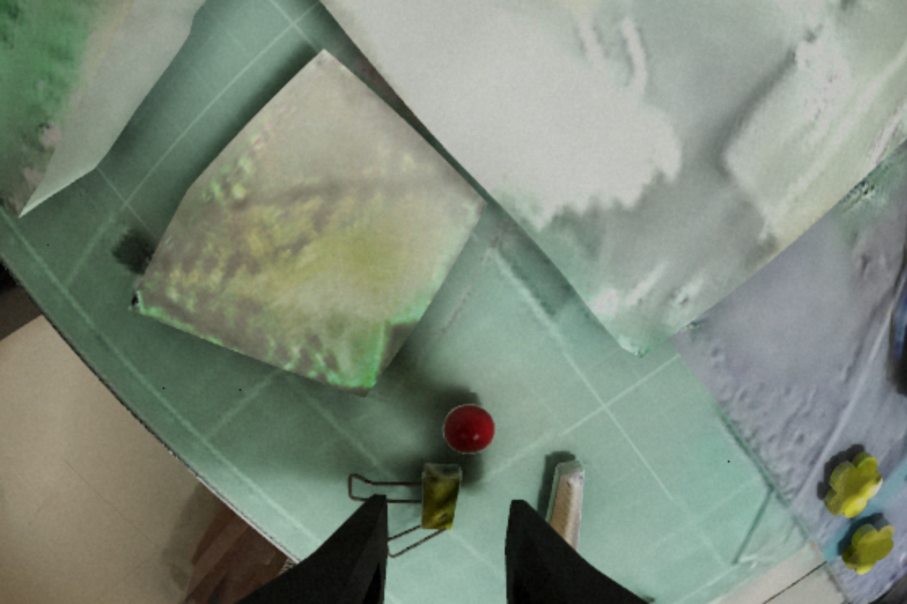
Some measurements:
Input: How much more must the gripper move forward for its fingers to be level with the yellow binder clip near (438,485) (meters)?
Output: 0.007 meters
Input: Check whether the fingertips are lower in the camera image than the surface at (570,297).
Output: yes
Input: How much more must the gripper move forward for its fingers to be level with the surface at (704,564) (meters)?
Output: 0.013 meters
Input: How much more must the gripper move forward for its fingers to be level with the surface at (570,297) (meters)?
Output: 0.013 meters
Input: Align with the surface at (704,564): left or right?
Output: right
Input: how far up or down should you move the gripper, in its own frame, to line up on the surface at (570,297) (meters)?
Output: up 0.045 meters
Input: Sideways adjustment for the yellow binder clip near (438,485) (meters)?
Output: left 0.002 meters
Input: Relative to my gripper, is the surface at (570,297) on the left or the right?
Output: right
